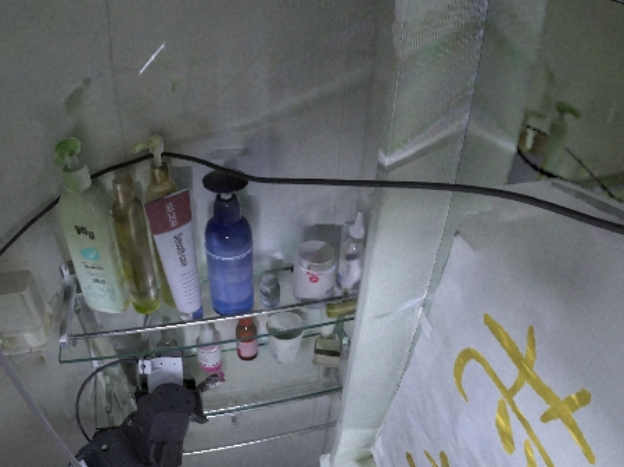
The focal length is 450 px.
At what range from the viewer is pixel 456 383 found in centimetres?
47.9

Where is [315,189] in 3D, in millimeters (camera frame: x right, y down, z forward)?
(5, -68, 684)

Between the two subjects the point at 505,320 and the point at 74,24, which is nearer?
the point at 505,320

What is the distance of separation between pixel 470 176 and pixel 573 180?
0.129 m

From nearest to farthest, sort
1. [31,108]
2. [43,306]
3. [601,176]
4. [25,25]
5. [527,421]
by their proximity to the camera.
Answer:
[601,176], [527,421], [25,25], [31,108], [43,306]

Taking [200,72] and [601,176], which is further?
[200,72]

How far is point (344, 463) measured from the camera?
77.9cm

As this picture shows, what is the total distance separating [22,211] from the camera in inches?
21.44

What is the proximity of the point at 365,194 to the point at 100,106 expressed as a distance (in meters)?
0.404

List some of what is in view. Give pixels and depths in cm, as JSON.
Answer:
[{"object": "yellow shower gel bottle", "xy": [137, 245], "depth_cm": 55.4}, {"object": "blue pump bottle", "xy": [222, 240], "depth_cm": 55.3}]

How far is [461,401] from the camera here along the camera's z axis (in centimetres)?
47.1

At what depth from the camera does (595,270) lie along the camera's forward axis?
27.7 cm

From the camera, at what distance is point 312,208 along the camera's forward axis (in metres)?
0.704

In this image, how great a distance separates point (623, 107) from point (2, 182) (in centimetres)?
68.2

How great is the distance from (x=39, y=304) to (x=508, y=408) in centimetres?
65.1

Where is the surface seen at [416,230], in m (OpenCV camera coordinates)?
(0.111, -0.002, 0.469)

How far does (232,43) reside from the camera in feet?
1.695

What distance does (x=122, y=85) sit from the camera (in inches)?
19.71
